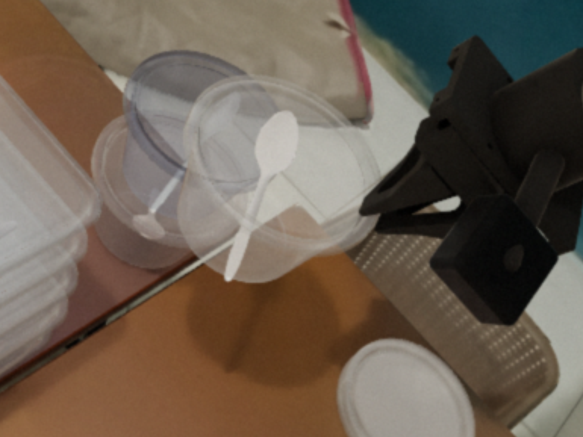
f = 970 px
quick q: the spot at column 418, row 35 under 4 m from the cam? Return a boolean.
true
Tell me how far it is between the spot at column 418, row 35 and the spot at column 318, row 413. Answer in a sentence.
The Euclidean distance from the spot at column 418, row 35 to the spot at column 318, row 413 measures 0.8 m.
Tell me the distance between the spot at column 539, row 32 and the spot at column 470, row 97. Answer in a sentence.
The distance of the spot at column 539, row 32 from the spot at column 470, row 97 is about 0.9 m.
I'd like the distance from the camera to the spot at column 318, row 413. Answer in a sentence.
The spot at column 318, row 413 has a depth from the camera of 0.7 m.
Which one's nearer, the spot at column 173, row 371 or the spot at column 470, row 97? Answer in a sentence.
Weighing the spot at column 173, row 371 against the spot at column 470, row 97 for camera distance, the nearer is the spot at column 470, row 97.
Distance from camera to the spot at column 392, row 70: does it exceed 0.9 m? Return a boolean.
true
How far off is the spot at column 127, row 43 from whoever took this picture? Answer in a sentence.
Along the camera's viewing axis, the spot at column 127, row 43 is 1.2 m out.
